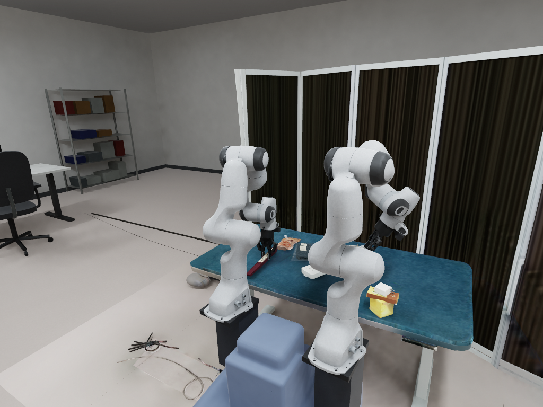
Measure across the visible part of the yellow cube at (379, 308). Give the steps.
Real size ~ 9.4 cm
Endpoints: (369, 306), (392, 311)
Apparent size = sqrt((392 - 369)**2 + (311 - 306)**2) = 24 px
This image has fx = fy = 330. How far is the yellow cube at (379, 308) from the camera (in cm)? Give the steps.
Distance from the camera = focal length * real size / apparent size = 330 * 9.4 / 24 = 129.2 cm
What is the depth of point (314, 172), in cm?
272.8
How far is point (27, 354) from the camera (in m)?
2.128
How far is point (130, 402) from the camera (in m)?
1.773
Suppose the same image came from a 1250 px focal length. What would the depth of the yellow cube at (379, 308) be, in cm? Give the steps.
Distance from the camera = focal length * real size / apparent size = 1250 * 9.4 / 24 = 489.6 cm
